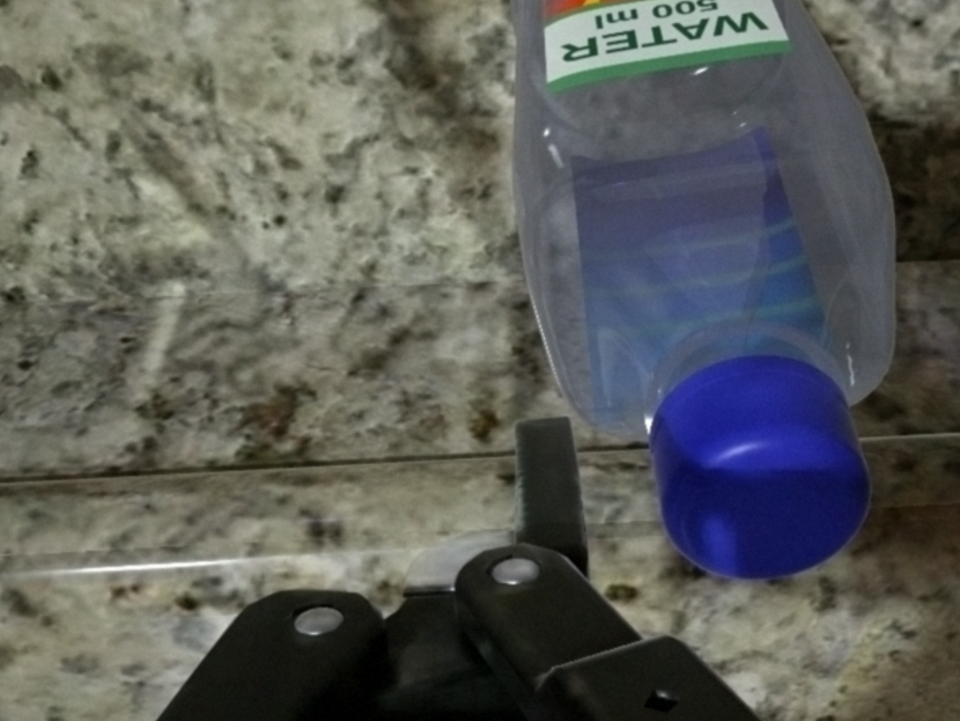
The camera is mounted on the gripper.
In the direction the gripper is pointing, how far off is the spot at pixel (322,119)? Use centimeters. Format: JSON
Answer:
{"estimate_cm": 18.6}
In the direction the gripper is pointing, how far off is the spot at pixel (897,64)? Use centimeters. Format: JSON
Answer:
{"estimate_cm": 18.3}
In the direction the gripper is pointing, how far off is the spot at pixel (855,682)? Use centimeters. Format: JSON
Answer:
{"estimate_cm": 10.6}
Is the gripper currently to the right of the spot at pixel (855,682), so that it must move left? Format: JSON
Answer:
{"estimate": false}
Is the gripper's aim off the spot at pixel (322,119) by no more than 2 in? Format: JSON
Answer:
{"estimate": false}
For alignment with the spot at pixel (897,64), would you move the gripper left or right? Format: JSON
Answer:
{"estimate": "right"}
